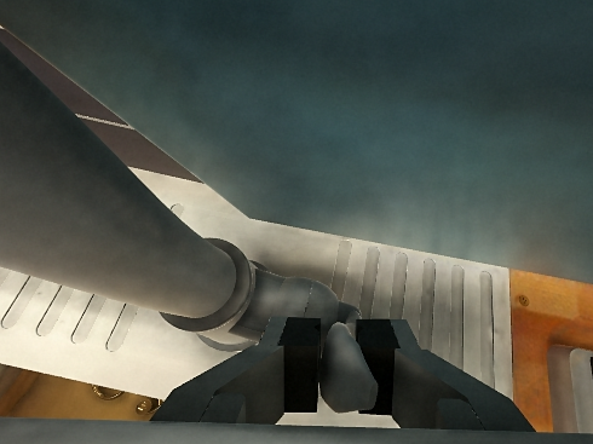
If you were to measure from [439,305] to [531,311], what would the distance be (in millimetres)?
59

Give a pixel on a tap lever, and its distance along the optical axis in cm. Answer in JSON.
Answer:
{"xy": [355, 379], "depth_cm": 6.1}

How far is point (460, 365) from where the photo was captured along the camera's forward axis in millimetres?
158

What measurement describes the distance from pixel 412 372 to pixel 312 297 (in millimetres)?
55

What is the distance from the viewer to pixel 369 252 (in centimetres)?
18.4

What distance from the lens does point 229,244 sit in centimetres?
11.3

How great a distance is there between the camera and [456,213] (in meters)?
0.072

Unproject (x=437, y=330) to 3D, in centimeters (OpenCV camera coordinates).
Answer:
(8.5, 6.4, 16.4)

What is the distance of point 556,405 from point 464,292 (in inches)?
2.80

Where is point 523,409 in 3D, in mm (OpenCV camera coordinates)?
(125, 102, 147)

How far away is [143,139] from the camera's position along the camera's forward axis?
170mm

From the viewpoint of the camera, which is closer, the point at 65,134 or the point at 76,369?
the point at 65,134

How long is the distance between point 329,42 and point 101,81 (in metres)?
0.044

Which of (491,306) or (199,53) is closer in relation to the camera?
(199,53)

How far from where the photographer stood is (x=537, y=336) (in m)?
0.160

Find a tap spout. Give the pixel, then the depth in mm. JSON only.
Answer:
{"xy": [15, 201], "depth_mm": 34}

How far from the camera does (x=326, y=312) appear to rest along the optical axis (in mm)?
113

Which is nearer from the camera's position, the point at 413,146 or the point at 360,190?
the point at 413,146

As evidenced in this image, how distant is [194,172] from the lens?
93mm
